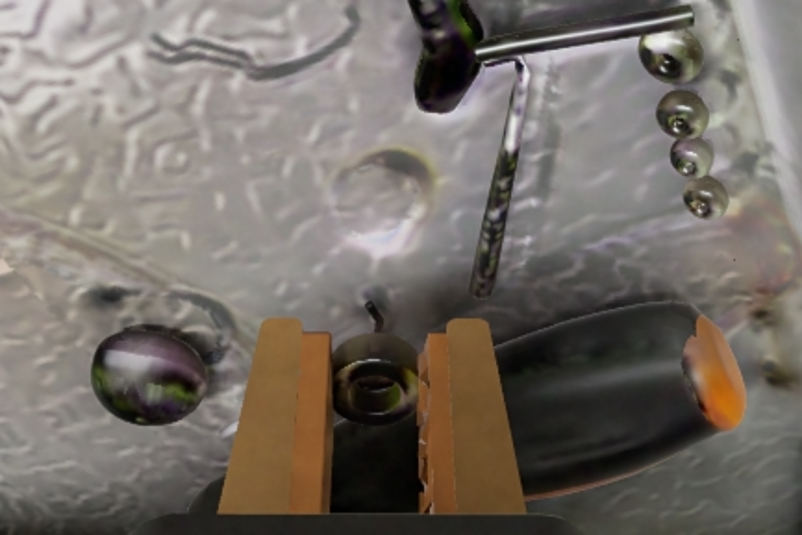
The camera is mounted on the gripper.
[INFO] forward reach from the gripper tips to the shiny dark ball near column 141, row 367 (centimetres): 2.1
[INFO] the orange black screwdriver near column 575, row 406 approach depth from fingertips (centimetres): 1.2
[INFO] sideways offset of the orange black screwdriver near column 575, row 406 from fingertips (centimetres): 2.4 to the right
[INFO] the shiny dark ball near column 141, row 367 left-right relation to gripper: left
